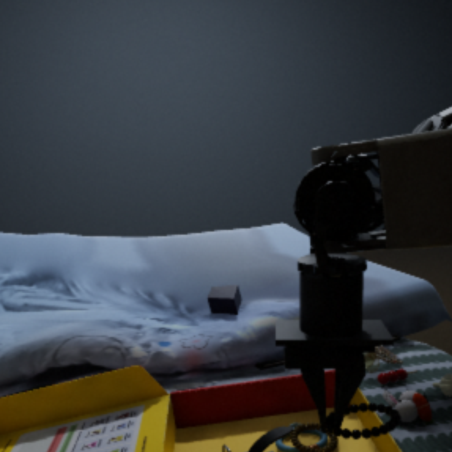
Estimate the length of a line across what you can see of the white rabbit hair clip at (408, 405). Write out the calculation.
Real span ~ 5.9 cm
Opposite edges: (386, 402), (429, 408)
Apparent span = sqrt((429 - 386)**2 + (408 - 402)**2) = 43 px
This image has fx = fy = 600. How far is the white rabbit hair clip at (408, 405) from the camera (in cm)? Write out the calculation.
Depth = focal length * real span / apparent span = 600 * 5.9 / 43 = 82.3 cm
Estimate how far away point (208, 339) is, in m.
1.085
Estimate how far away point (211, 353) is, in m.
1.057
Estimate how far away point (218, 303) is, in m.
1.186
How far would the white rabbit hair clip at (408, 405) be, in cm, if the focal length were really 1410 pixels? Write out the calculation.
Depth = focal length * real span / apparent span = 1410 * 5.9 / 43 = 193.5 cm
